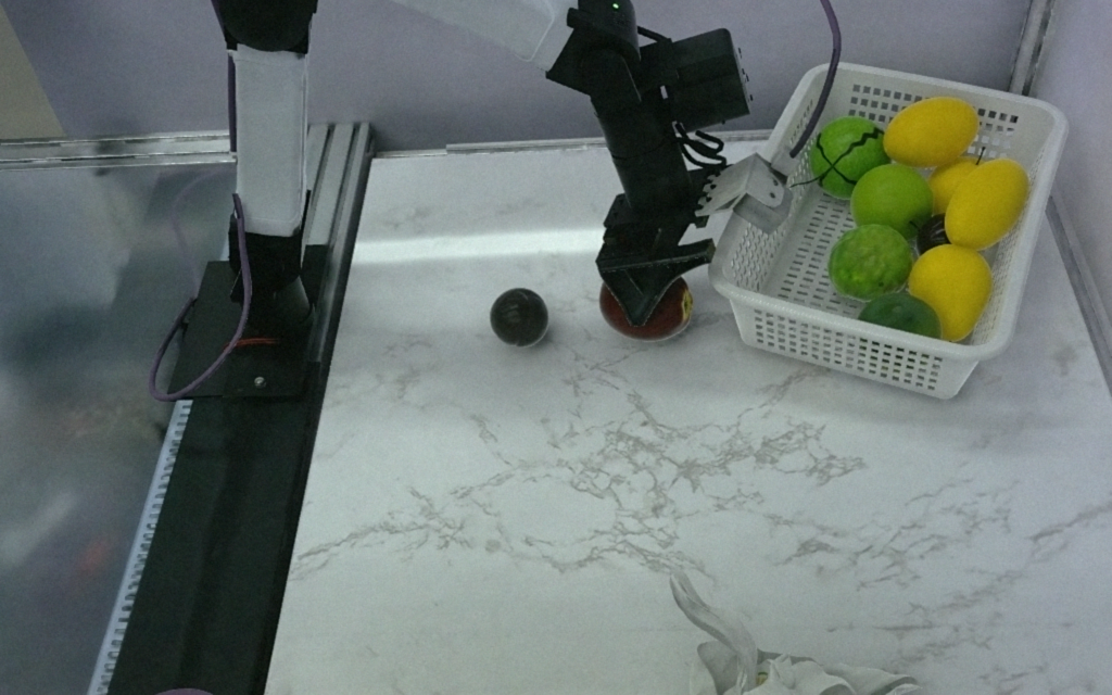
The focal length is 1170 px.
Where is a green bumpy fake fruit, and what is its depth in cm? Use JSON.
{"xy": [875, 254], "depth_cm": 106.0}
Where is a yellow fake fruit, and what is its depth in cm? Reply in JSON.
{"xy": [951, 135], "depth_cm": 110.7}
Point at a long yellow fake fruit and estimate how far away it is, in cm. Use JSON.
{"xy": [989, 215], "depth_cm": 104.0}
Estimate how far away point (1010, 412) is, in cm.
102.2
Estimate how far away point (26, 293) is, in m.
1.219
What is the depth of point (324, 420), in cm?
107.6
